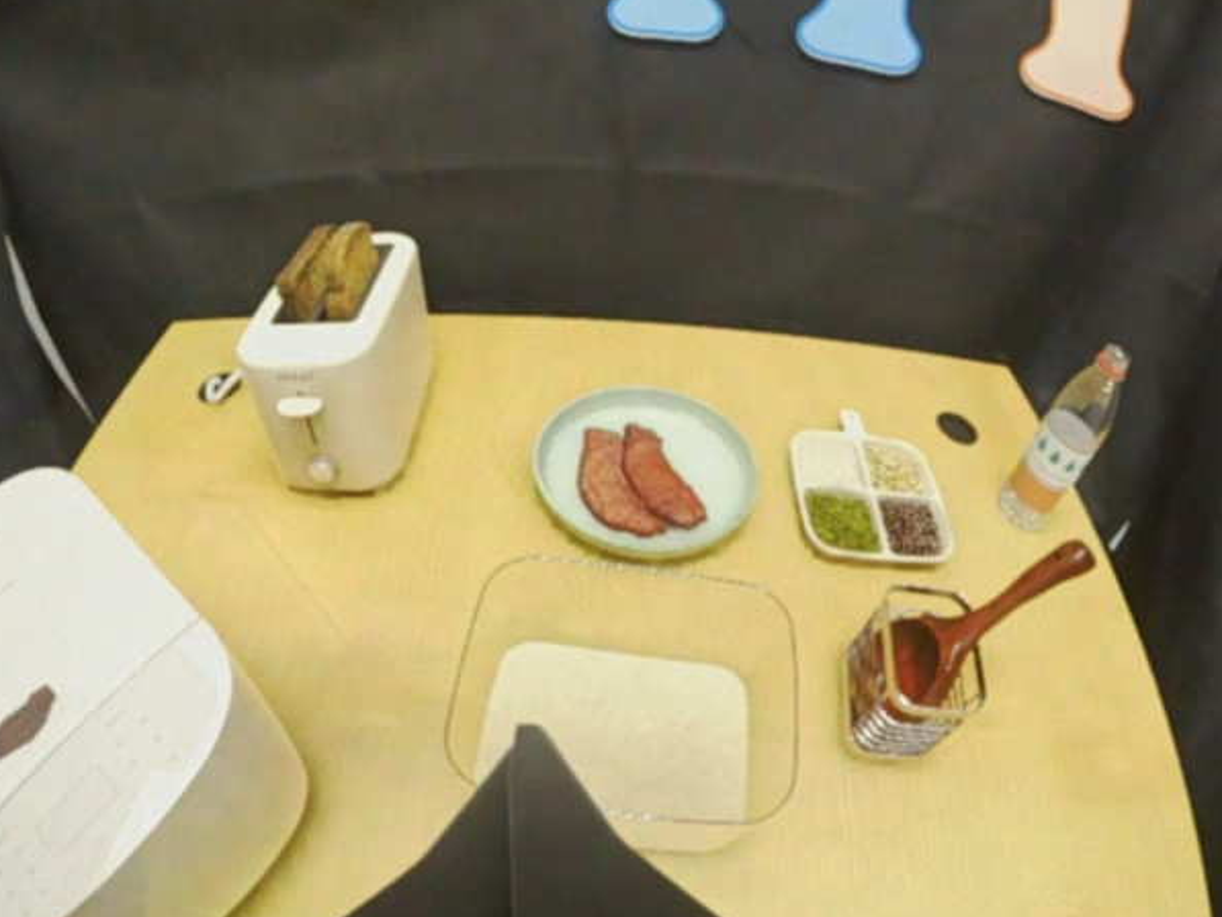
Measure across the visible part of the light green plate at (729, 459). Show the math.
Actual size ≈ 21.0 cm
Edge pixels: (534, 472), (758, 472)
Apparent size = 758 − 534 = 224 px
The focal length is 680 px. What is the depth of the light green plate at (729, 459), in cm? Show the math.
Distance = focal length × actual size / apparent size = 680 × 21.0 / 224 = 63.8 cm
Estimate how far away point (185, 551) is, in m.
0.586
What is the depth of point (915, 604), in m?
0.545
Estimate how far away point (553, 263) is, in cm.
84.6
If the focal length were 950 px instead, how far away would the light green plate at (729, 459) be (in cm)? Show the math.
Distance = focal length × actual size / apparent size = 950 × 21.0 / 224 = 89.1 cm
